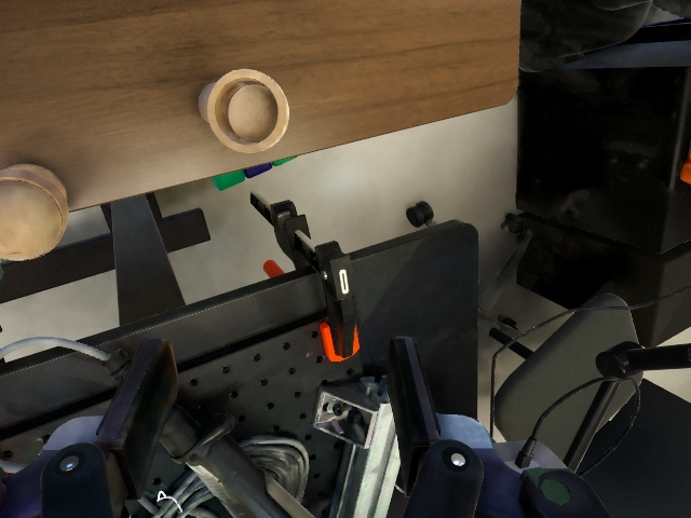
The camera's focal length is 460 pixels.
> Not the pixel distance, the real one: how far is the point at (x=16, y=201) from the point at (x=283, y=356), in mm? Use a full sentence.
The point at (x=16, y=201) and the point at (x=283, y=356) sit about 217 mm from each other.
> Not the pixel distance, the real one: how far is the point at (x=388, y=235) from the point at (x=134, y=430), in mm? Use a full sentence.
The point at (x=388, y=235) and the point at (x=134, y=430) sit about 1202 mm from each other.
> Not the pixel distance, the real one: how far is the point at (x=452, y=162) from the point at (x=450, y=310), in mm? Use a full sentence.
The point at (x=452, y=162) and the point at (x=450, y=310) sit about 935 mm from each other.
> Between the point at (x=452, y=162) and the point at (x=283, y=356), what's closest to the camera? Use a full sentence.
Looking at the point at (x=452, y=162) and the point at (x=283, y=356), the camera sits closer to the point at (x=283, y=356).
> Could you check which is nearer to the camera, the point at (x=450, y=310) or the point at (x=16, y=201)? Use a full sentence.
Of the point at (x=450, y=310) and the point at (x=16, y=201), nearest the camera position is the point at (x=16, y=201).
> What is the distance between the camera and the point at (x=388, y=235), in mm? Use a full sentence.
Measured from the camera, the point at (x=388, y=235) is 1292 mm away.
